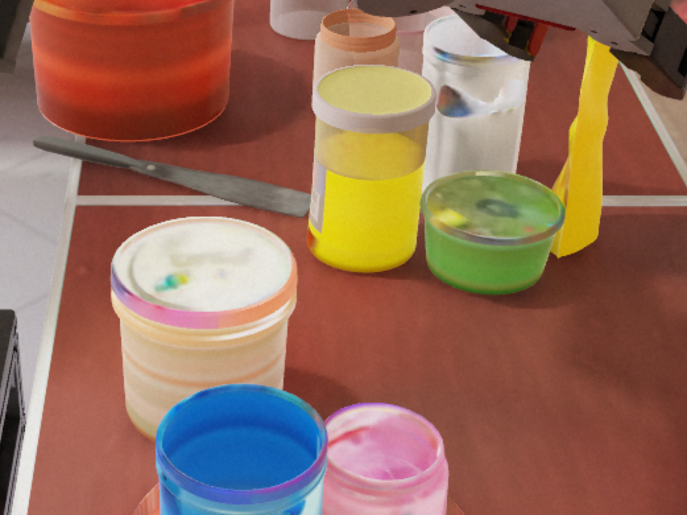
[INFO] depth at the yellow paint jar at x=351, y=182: 120.6 cm.
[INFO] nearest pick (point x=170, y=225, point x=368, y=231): Point x=170, y=225.
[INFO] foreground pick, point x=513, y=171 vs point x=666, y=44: Point x=666, y=44.
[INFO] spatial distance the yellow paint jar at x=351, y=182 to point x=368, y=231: 4.9 cm.
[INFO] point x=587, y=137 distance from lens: 123.5 cm.
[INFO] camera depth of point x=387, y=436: 95.5 cm.
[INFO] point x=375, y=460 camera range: 96.1 cm.
